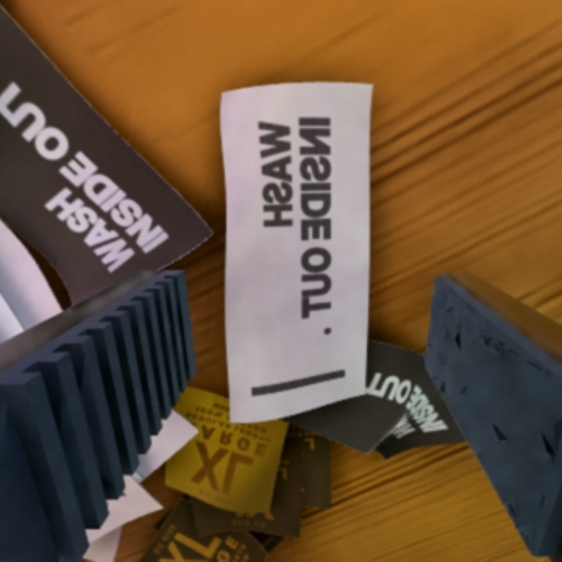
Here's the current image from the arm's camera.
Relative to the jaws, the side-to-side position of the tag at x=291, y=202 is 0.4 cm to the left.
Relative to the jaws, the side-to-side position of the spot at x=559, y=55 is 6.4 cm to the right.
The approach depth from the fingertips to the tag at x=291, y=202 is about 2.1 cm.
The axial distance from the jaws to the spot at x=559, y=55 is 3.0 cm.
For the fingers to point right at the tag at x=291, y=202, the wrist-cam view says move up.
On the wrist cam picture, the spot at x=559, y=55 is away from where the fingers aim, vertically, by 6.0 cm up.
